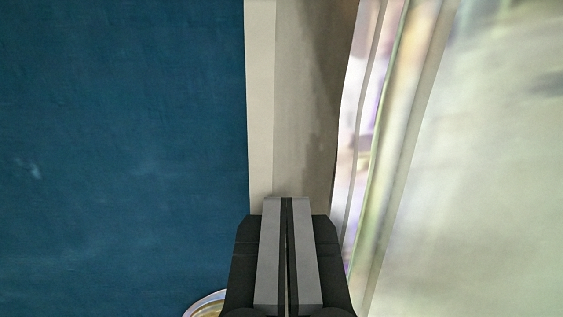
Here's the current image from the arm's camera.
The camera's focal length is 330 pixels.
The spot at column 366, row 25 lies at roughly 0.07 metres from the camera.
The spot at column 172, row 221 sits 0.17 metres from the camera.
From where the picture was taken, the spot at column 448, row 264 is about 0.10 metres away.
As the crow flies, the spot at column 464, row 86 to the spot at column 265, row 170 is 0.05 metres.
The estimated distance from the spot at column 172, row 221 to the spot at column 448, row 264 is 0.13 metres.
